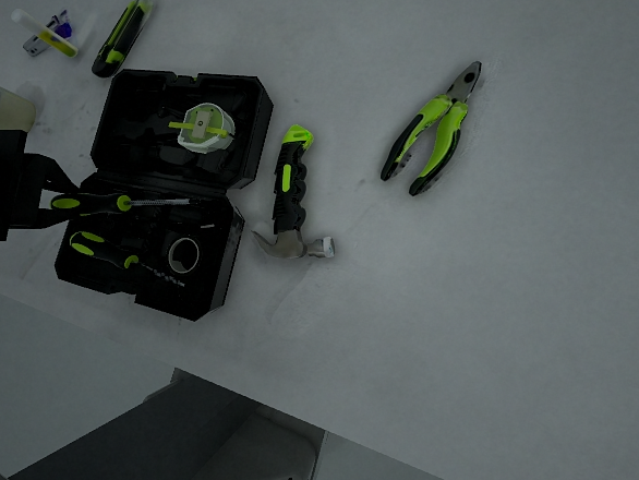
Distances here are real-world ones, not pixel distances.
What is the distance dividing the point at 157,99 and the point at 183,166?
0.450 feet

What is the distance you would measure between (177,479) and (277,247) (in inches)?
18.39

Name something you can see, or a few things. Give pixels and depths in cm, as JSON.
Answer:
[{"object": "glue stick", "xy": [53, 37], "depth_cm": 43.8}, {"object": "tape measure", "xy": [203, 122], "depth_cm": 33.9}]

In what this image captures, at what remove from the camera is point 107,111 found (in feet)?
1.294

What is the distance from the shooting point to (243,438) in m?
0.744

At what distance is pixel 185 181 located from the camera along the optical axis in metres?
0.352

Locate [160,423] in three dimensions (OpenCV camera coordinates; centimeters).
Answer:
(-26.2, 30.0, 50.8)

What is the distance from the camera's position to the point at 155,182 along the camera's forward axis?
0.364m

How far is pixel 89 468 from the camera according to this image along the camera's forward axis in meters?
0.405

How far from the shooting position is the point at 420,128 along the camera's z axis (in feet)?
0.972

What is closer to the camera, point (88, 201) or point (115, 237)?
point (88, 201)

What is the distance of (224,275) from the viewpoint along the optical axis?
342 mm

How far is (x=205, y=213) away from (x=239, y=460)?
63.9cm

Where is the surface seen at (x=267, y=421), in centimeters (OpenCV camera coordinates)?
(-13.7, 49.1, 82.5)

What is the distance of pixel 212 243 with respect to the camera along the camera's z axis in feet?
1.196

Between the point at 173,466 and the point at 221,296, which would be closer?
the point at 221,296

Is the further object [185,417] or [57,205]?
[185,417]

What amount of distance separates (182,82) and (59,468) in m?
0.522
